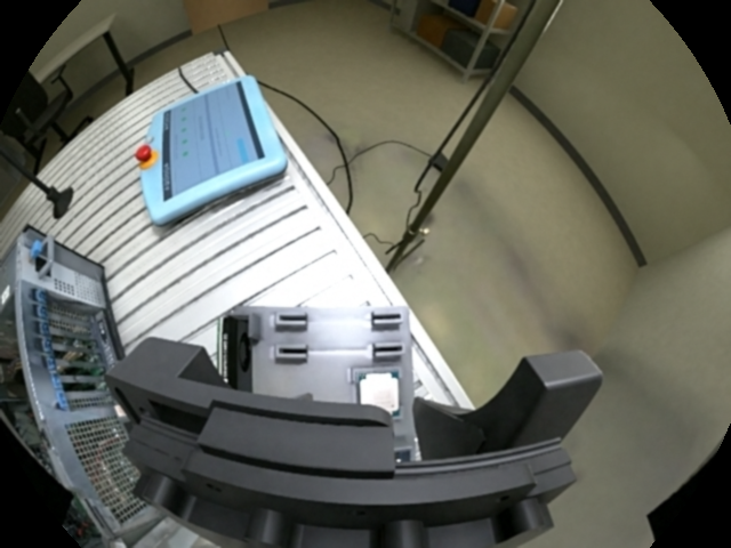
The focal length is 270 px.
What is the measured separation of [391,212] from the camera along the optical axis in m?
1.230

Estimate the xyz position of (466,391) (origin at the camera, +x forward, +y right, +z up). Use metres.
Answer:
(1.032, 0.431, -0.499)

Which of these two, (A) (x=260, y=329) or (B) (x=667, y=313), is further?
(B) (x=667, y=313)

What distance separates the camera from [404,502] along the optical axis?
0.078ft

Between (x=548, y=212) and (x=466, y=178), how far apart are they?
0.591 m

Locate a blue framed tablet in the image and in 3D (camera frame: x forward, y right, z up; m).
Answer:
(208, 162), at (0.313, -0.219, 0.155)

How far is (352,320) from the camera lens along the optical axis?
0.319m

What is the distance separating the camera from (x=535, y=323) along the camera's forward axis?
1157mm

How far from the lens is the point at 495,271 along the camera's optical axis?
47.60 inches

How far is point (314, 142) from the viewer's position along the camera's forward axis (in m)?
1.309

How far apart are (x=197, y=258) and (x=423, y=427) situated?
343 mm

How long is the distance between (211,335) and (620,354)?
67.22 inches

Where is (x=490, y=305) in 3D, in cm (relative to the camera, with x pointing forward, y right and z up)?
(115.6, 57.5, -14.5)

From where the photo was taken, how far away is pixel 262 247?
338 millimetres

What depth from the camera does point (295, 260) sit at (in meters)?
0.338

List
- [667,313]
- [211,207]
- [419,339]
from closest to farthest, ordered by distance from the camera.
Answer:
[419,339] < [211,207] < [667,313]

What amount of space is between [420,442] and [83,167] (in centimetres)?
77.5

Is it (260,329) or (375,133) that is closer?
(260,329)
